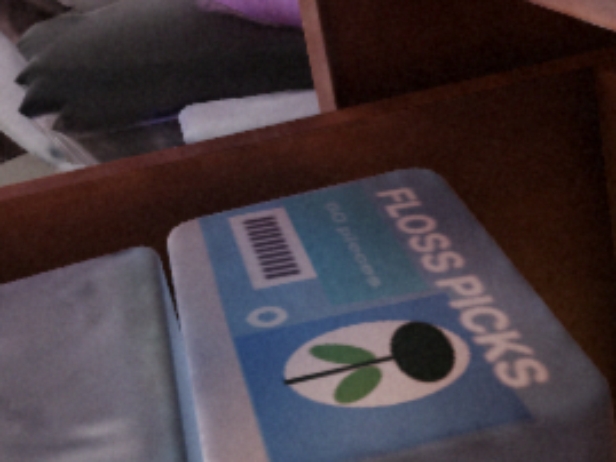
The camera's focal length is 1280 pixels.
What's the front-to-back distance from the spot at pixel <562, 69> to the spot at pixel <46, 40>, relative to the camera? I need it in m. The gap is 0.57 meters.
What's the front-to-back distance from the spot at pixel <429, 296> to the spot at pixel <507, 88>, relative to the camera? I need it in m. The gap is 0.06 meters.
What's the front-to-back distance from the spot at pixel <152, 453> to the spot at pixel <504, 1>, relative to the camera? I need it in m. The gap is 0.11 meters.
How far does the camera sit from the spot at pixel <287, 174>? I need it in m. 0.23 meters from the camera.
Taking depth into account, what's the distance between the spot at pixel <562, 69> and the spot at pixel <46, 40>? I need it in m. Straight line: 0.62 meters.
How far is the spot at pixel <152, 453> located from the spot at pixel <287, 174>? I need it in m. Close to 0.09 meters.
